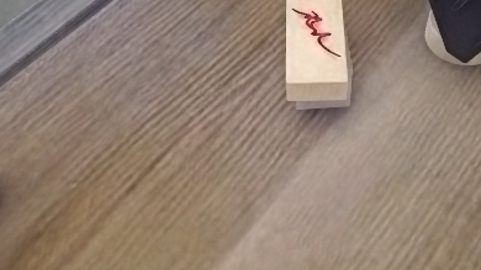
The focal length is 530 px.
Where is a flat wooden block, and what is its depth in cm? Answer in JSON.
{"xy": [307, 77], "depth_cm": 24.2}
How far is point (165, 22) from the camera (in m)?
0.337
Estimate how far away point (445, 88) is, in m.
0.290
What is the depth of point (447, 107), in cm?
28.2
